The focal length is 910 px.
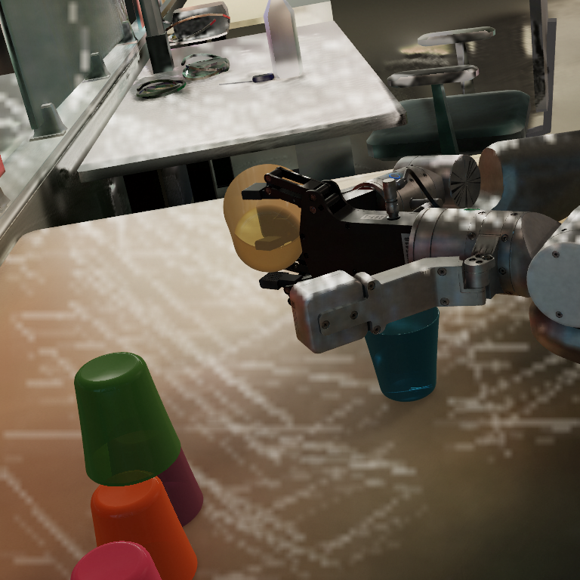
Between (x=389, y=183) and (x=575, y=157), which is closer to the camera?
(x=389, y=183)

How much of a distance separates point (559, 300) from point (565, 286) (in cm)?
1.0

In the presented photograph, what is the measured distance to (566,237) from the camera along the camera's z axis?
55.2 centimetres

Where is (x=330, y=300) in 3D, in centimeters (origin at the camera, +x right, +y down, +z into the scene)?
(2.5, 0.6, 56.1)

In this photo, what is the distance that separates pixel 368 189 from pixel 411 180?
5.0 cm

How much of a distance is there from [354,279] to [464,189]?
0.413m

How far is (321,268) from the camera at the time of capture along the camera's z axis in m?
0.696

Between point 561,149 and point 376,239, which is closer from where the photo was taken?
point 376,239

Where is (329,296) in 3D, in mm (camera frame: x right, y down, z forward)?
(25, 4, 560)

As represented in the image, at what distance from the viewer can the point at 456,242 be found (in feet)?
1.996

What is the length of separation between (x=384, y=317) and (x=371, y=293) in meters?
0.020

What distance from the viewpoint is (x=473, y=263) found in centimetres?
57.6

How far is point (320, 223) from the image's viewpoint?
67.8 centimetres

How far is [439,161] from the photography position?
94.1 centimetres

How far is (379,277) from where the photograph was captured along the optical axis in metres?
0.580

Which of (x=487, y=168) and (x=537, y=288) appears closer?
(x=537, y=288)

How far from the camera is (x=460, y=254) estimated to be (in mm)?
607
